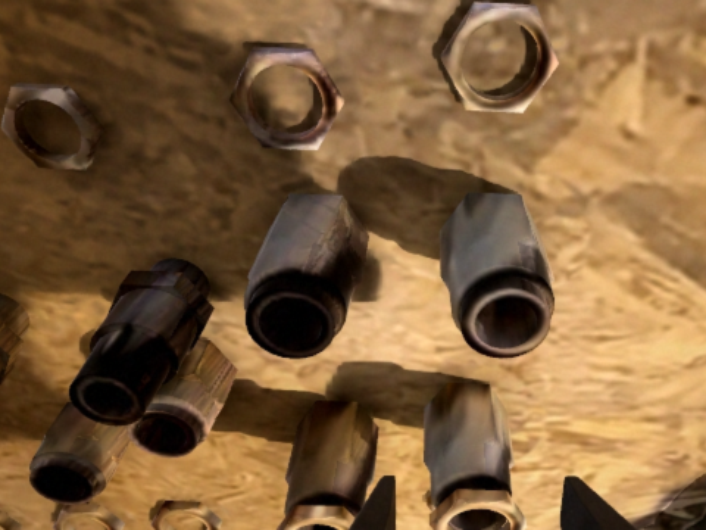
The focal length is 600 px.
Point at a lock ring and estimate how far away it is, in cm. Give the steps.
Location: (525, 94)
Opposite edges: (439, 54), (557, 60)
Size in the image = sqrt((557 - 439)**2 + (60 - 54)**2) = 118 px
Real size ~ 2.9 cm
Distance = focal length * real size / size in the image = 600 * 2.9 / 118 = 14.7 cm
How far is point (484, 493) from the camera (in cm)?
17.2
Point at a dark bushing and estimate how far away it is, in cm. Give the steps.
Location: (175, 298)
Opposite edges: (99, 422), (187, 260)
Size in the image = sqrt((187 - 99)**2 + (422 - 260)**2) = 184 px
Real size ~ 5.2 cm
Distance = focal length * real size / size in the image = 600 * 5.2 / 184 = 17.0 cm
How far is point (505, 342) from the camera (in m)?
0.146
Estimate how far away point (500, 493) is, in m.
0.172
